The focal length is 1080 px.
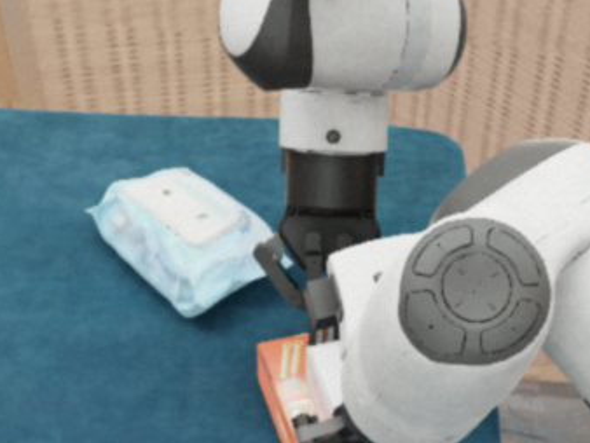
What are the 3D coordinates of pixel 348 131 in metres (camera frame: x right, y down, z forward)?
(0.042, -0.070, 0.843)

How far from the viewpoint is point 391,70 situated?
29.99 inches

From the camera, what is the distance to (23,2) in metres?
1.609

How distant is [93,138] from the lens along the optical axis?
4.110 ft

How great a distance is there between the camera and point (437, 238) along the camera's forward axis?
495 millimetres

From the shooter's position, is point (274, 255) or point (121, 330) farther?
point (121, 330)

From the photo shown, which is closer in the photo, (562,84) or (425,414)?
(425,414)

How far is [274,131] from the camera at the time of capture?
1.267m

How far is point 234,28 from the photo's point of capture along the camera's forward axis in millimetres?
733

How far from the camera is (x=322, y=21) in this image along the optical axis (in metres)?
0.717

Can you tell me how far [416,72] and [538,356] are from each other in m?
1.197

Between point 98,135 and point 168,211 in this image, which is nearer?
point 168,211

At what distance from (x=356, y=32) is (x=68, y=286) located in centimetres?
45.2

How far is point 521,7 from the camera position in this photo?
1474 millimetres

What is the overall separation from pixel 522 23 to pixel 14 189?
2.393ft

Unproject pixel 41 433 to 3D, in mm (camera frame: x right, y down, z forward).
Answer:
(-207, 173, 908)

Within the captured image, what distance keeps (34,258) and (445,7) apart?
0.520 m
